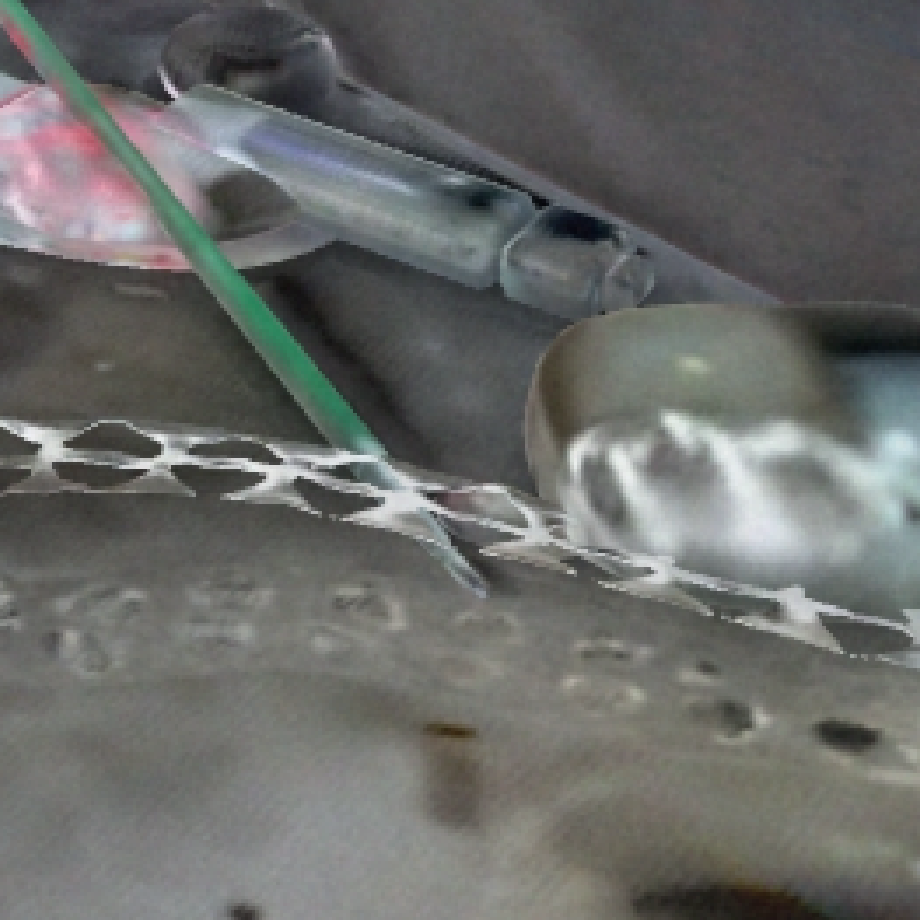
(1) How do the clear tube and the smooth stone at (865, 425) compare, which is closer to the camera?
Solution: smooth stone
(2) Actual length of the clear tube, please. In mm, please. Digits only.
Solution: 84
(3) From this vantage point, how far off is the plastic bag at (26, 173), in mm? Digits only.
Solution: 419
